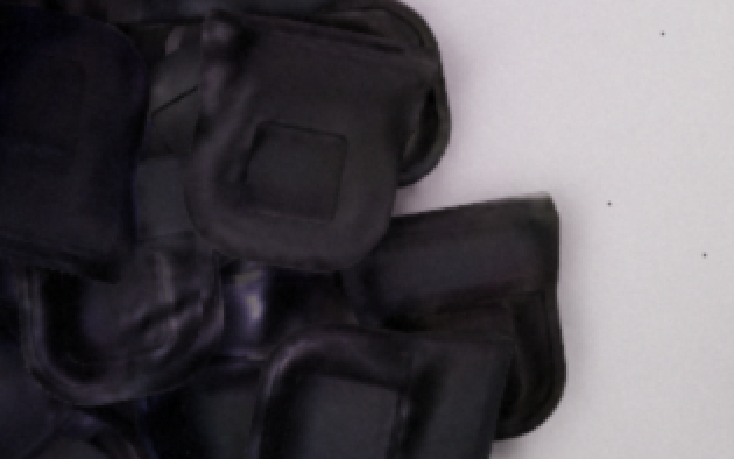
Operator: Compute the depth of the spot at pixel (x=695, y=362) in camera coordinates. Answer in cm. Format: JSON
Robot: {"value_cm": 22.4}
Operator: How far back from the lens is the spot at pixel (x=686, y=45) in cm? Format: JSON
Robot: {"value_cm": 22.1}
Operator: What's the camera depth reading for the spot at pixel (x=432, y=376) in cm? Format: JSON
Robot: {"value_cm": 20.6}
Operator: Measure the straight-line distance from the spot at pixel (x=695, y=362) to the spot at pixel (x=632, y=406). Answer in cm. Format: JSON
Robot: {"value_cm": 1.5}
